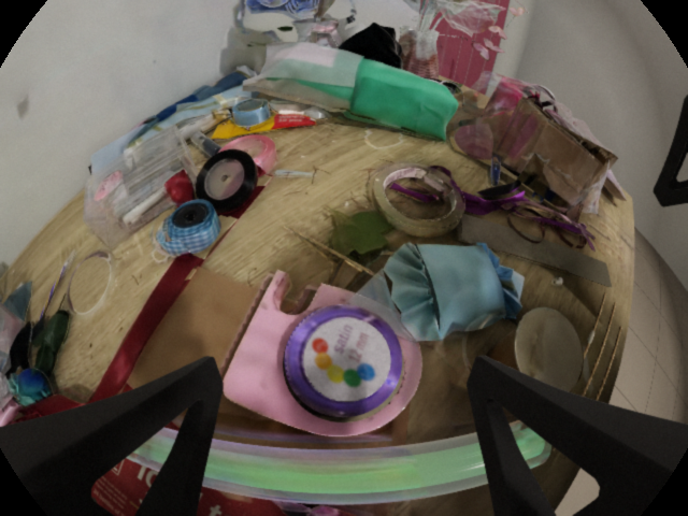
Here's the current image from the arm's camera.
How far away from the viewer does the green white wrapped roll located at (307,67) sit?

10.9 in

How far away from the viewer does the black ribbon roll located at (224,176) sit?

10.2 in

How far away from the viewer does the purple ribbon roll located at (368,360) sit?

5.6 in

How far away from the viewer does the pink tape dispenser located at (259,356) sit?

6.2 in

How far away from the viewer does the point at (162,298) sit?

8.1 in

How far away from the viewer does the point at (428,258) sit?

7.4 in

